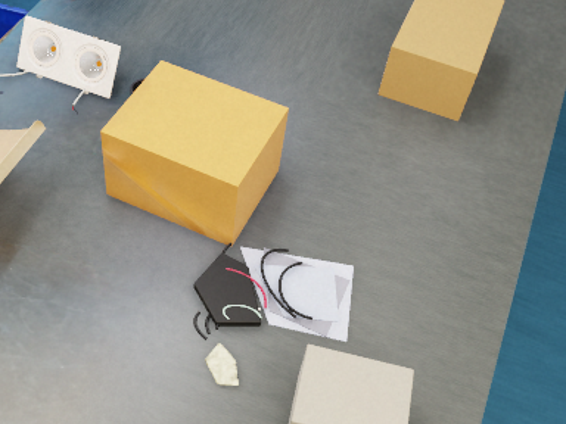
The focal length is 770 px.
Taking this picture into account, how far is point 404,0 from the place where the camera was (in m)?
2.350

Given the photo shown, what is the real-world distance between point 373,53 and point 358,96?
0.617 ft

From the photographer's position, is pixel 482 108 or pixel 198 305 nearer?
pixel 198 305

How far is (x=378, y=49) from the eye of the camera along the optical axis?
2.189m

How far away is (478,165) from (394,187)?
0.238 meters

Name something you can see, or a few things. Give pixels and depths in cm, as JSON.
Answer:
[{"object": "black pentagonal slab", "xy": [218, 290], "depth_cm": 158.9}, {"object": "beige box", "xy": [375, 411], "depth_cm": 134.7}, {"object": "brown carton", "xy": [186, 119], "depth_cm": 163.8}]

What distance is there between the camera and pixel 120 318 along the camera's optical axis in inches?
60.65

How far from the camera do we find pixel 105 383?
56.92 inches

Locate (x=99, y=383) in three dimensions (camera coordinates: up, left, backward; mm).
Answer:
(-329, 352, -1444)

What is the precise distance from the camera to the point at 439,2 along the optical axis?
6.842 ft

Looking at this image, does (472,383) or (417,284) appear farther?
(417,284)

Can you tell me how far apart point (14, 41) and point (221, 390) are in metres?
1.154

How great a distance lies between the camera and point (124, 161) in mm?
1627

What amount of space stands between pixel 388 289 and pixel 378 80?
68.1 cm

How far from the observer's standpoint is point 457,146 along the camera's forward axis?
197.5cm

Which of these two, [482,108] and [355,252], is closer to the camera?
[355,252]

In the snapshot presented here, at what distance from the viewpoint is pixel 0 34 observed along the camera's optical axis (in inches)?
97.20

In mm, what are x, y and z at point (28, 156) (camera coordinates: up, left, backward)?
(131, 599, -1789)
